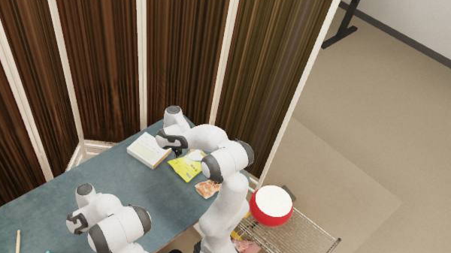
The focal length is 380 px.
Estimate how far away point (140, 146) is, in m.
2.293
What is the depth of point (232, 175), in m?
1.442
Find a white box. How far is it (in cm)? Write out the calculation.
Location: (148, 152)
Edge pixels: (135, 141), (163, 159)
Span in the image = sqrt((163 - 135)**2 + (159 - 141)**2) = 33 px
Real span ~ 21.5 cm
Distance from the camera = focal length * real span / span in the image = 380 * 21.5 / 33 = 247.6 cm
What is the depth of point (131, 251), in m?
1.239
